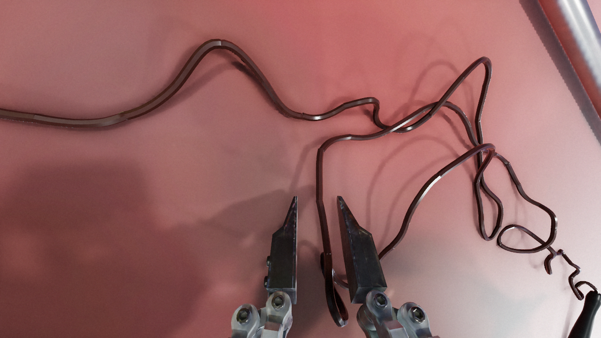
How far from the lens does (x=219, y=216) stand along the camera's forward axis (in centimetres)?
13.4

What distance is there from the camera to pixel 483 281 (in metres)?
0.24

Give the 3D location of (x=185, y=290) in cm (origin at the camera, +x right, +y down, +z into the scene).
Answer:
(-7.3, 7.8, 13.2)

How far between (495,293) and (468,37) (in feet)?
0.96

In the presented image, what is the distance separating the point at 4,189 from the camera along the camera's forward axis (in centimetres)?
10.0

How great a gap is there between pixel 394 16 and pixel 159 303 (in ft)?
0.86

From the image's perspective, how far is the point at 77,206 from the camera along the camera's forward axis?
0.11 metres

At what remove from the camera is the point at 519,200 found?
0.827 ft

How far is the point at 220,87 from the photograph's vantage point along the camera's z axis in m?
0.13

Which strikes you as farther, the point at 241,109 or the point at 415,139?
the point at 415,139

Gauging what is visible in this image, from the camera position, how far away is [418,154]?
18.8 centimetres

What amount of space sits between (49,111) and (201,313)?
14.1cm

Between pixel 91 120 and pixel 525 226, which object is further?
pixel 525 226

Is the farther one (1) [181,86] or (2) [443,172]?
(2) [443,172]

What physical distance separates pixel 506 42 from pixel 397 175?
19.1cm

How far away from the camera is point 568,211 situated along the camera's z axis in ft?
0.98

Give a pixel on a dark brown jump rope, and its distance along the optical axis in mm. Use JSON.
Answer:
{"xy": [161, 98], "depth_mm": 111}

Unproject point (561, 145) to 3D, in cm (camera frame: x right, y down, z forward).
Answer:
(34.5, -3.1, 27.3)
